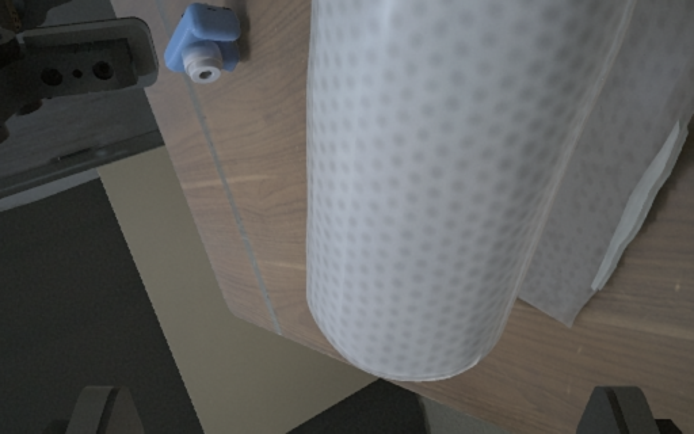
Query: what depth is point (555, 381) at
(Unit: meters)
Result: 0.412 m
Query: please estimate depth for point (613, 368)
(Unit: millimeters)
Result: 364 mm
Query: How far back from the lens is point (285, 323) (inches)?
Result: 32.8 in
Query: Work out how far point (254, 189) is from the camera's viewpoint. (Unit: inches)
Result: 29.4 in
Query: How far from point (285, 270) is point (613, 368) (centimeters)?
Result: 45.4 cm
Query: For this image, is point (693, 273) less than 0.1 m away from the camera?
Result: No
